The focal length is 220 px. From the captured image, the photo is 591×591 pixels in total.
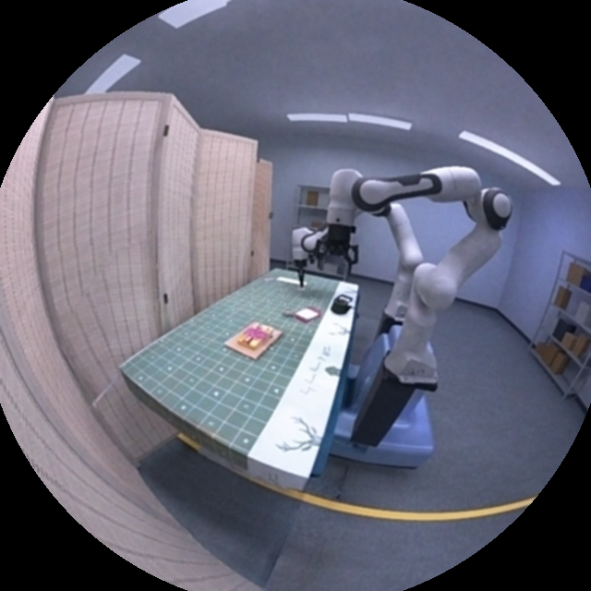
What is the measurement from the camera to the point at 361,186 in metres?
0.482

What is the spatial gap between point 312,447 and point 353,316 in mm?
785

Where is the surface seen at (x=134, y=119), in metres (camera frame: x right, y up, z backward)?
(-0.529, 0.578, -0.398)

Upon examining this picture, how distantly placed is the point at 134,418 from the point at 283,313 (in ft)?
3.046

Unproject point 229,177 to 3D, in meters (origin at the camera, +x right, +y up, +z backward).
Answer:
(-0.380, 0.677, -1.081)

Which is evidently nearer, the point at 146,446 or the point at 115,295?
the point at 115,295

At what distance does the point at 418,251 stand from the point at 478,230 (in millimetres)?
470

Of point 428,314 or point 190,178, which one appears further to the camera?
point 190,178

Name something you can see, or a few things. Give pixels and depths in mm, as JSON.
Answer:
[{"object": "pink spiral notebook", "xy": [253, 355], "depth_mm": 739}]

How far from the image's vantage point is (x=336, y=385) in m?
0.650

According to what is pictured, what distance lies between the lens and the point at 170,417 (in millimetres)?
483

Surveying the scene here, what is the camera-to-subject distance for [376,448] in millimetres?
835

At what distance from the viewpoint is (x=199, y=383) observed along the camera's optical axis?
1.908ft

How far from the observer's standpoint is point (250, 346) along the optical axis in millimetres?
761

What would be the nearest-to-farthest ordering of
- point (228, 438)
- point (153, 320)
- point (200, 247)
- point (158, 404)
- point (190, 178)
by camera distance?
1. point (228, 438)
2. point (158, 404)
3. point (153, 320)
4. point (190, 178)
5. point (200, 247)

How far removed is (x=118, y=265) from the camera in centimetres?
55.6

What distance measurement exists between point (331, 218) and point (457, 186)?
399 mm

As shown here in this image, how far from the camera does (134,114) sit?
38.9cm
